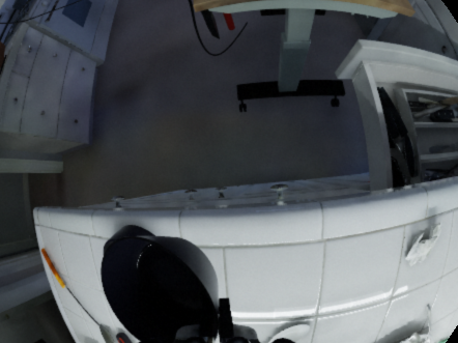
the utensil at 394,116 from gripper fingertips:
43.2 cm
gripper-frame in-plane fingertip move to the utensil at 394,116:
35.0 cm to the right, 20.1 cm up
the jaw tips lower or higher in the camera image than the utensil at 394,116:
lower
